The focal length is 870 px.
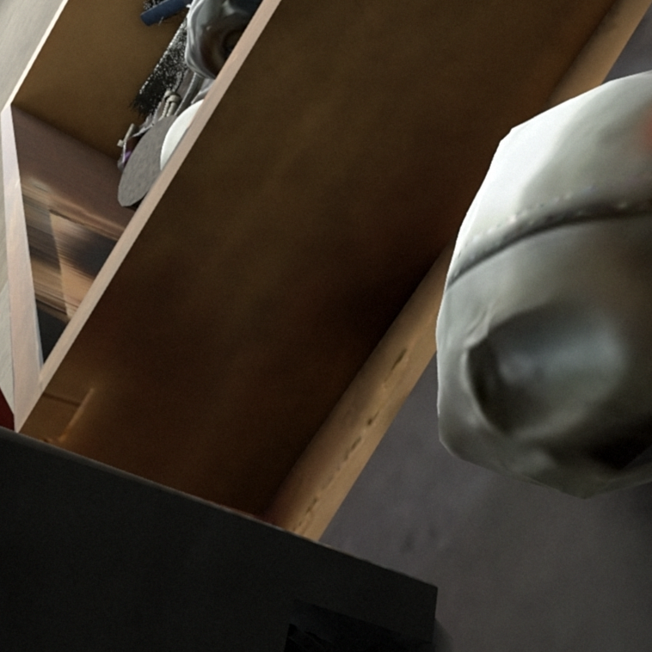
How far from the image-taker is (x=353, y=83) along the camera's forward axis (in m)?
0.278

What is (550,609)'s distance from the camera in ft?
0.651

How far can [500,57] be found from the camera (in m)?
0.290

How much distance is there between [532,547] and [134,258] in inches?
5.98

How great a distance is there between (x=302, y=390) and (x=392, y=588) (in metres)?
0.209

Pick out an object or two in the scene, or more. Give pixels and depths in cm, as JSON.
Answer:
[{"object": "blue brush", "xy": [160, 13], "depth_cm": 60.9}, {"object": "wire brush", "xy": [169, 61], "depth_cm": 60.8}]

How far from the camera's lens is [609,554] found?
0.192 metres

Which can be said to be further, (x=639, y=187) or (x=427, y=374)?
(x=427, y=374)

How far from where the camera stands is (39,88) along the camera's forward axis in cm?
63.3

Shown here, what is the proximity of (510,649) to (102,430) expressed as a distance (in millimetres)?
163

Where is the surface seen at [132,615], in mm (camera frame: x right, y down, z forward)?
(-21, 32, 98)

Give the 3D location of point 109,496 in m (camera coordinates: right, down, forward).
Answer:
(-0.025, 0.020, 0.101)

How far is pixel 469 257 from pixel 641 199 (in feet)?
0.110

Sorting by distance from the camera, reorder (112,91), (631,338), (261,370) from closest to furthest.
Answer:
(631,338) → (261,370) → (112,91)

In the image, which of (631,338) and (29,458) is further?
(631,338)

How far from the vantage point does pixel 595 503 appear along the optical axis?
0.655ft

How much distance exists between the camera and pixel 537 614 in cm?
20.1

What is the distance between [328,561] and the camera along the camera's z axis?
114 mm
